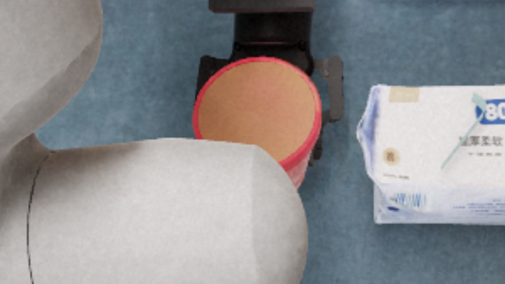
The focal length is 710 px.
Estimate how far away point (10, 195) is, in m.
0.351
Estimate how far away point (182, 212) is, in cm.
32.8
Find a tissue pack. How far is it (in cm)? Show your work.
Position in the image: (495, 194)
Edge pixels: (470, 85), (470, 225)
Size in the image = 225 - 85 = 140 px
True size: about 12.6 cm
Distance = focal length * true size / size in the image = 710 * 12.6 / 140 = 63.9 cm
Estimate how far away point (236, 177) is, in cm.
33.3
